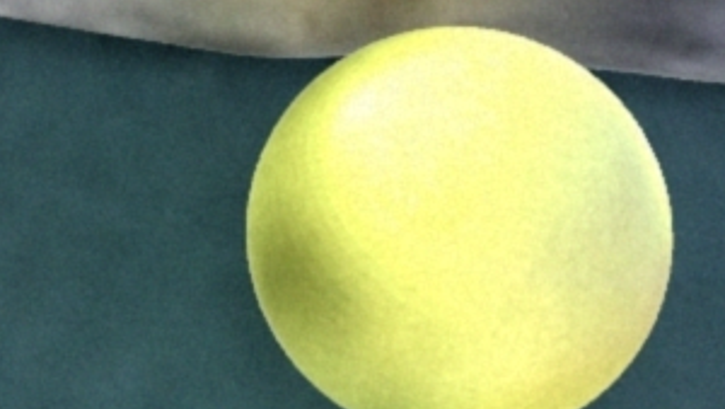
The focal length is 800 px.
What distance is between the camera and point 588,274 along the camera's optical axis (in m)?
0.105

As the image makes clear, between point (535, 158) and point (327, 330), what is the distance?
3.6cm

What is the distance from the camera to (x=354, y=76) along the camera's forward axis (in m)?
0.117

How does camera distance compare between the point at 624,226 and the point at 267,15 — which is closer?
the point at 624,226

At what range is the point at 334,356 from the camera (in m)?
0.112

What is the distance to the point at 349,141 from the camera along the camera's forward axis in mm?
109

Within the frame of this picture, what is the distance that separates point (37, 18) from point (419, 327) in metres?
0.112

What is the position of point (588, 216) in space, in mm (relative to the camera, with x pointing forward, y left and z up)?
(105, -28, -2)

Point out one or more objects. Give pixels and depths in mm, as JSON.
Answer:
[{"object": "yellow ball", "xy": [472, 163], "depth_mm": 103}]

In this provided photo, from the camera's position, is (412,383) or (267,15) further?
(267,15)

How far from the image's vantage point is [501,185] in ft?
0.338

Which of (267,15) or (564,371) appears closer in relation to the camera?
(564,371)

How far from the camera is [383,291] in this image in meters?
0.104

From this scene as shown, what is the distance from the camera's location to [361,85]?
0.374 ft

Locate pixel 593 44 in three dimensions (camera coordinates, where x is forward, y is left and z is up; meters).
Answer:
(0.178, -0.049, 0.034)

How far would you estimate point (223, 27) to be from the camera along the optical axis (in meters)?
0.171

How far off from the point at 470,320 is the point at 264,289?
0.108ft

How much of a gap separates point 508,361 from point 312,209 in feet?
0.106
